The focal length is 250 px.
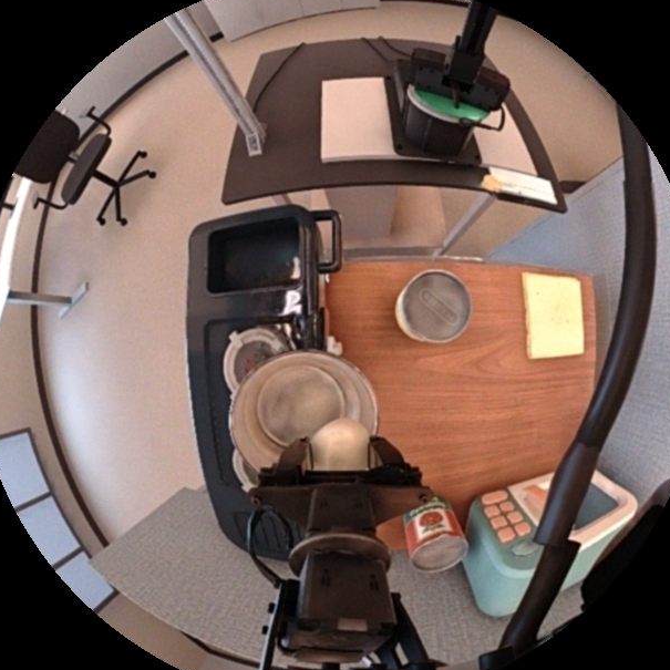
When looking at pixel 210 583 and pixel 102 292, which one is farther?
pixel 102 292

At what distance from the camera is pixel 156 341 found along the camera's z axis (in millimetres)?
1120

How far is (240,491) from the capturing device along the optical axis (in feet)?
0.803

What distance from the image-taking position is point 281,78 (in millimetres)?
295

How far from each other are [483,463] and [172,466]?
5.107 ft

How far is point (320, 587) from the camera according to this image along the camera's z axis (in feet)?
0.159

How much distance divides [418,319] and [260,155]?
321mm

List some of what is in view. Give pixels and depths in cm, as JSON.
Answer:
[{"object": "red tomato sauce can", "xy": [424, 531], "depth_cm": 20.1}, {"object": "yellow cloth", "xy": [558, 315], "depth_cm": 23.2}]

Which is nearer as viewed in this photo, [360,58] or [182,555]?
[182,555]

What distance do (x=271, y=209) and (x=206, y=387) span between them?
20.3 cm

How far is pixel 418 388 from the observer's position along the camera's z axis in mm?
265

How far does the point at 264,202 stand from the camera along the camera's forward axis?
104.2 centimetres

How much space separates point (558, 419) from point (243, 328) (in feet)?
1.382

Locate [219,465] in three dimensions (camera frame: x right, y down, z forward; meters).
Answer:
(-0.138, 0.154, 0.250)

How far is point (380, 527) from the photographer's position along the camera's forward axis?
26.8 centimetres

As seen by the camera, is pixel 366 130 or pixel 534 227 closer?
pixel 366 130

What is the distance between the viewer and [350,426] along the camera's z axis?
0.563ft

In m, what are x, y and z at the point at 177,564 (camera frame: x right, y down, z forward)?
(-0.231, 0.330, 0.204)
